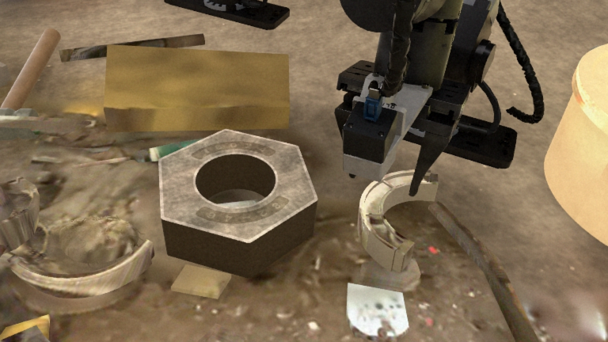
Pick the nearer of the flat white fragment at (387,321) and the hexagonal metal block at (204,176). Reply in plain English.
The flat white fragment at (387,321) and the hexagonal metal block at (204,176) differ in depth, and the closer of them is the flat white fragment.
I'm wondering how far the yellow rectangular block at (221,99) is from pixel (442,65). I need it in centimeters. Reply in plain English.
Going straight from pixel (442,65) to the yellow rectangular block at (221,99) covers 26.3 centimetres.
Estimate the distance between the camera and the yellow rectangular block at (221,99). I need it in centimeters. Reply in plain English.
The depth at the yellow rectangular block at (221,99) is 56.2 centimetres.
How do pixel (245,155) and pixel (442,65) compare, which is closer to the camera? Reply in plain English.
Pixel (245,155) and pixel (442,65) differ in depth, and the closer of them is pixel (442,65).
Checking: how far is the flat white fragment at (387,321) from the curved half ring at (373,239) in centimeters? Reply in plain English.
From the flat white fragment at (387,321) to the curved half ring at (373,239) it is 6.7 centimetres.
